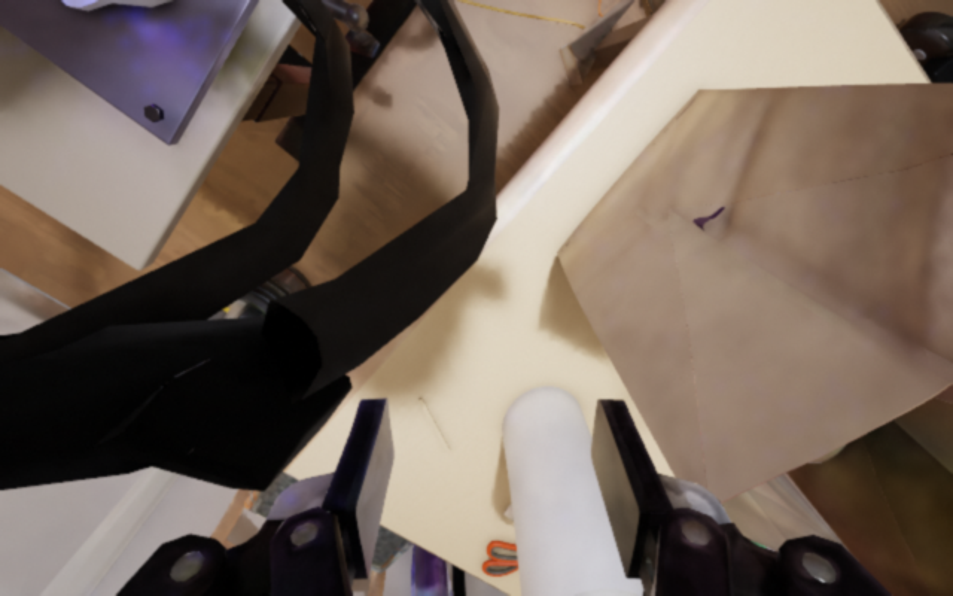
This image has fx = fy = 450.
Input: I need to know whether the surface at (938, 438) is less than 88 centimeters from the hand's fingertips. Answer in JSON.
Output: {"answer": true}
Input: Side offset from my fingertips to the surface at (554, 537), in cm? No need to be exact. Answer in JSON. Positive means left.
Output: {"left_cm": -7}
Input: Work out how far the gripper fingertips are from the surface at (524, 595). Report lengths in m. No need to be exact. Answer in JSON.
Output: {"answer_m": 0.38}
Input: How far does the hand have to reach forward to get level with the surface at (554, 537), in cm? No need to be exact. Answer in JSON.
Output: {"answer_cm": 18}
